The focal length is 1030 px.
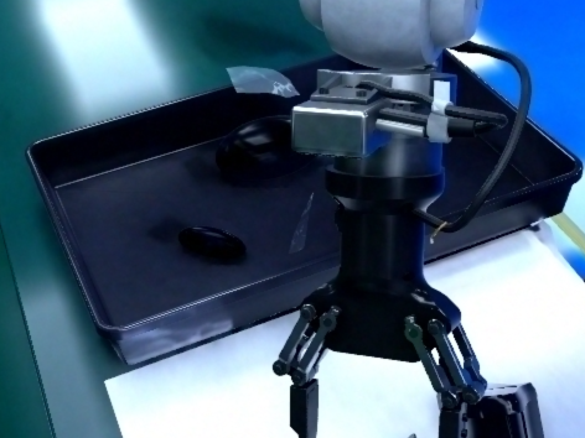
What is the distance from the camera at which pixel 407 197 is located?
56.3cm

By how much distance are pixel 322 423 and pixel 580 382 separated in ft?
0.67

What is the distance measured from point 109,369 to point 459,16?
455 millimetres

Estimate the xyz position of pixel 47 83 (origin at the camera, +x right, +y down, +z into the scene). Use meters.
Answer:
(-0.291, -0.161, 1.234)

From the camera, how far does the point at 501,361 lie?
2.687 ft

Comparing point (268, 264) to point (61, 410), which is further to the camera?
point (268, 264)

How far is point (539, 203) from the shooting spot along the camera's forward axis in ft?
3.04

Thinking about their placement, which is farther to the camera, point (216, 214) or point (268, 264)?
point (216, 214)

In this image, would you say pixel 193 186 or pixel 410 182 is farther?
pixel 193 186

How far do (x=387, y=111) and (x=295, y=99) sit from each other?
0.62 metres

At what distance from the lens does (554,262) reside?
0.91 metres

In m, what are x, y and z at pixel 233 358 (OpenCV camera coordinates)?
(-0.048, 0.115, 0.846)

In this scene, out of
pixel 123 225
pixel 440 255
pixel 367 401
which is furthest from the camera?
pixel 123 225

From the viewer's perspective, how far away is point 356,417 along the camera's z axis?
786 millimetres

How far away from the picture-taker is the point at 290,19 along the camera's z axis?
1312 mm

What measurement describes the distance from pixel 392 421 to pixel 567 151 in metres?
0.32

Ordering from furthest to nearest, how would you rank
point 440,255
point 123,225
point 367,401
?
point 123,225, point 440,255, point 367,401

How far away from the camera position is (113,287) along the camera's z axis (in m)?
0.92

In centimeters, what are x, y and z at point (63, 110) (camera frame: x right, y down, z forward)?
(-26.1, -12.4, 118.2)

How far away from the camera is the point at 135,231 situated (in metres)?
0.99

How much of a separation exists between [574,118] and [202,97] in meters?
1.53

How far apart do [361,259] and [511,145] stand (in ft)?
0.35

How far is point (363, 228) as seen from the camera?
1.897 ft
